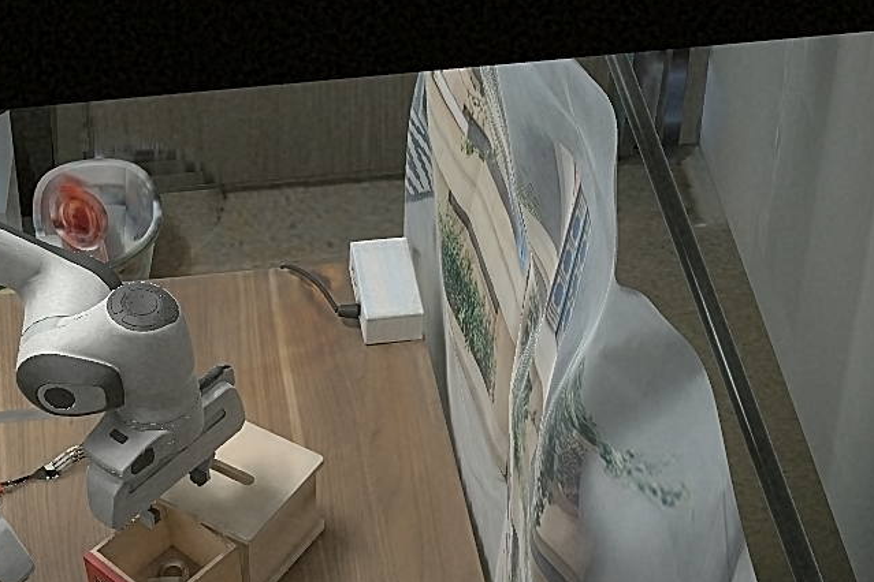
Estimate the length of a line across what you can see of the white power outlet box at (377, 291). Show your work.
Physical size ≈ 7.6 cm
Edge pixels: (355, 296), (418, 284)
Size in the image = sqrt((418 - 355)^2 + (296 - 284)^2) = 64 px
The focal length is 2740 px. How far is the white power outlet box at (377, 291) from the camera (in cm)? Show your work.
Distance = focal length * physical size / size in the image = 2740 * 7.6 / 64 = 325.4 cm
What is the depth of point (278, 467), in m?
2.987
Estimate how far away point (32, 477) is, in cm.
314.3
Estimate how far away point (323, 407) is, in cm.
320.9
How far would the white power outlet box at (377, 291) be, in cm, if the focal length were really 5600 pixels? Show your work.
Distance = focal length * physical size / size in the image = 5600 * 7.6 / 64 = 665.0 cm
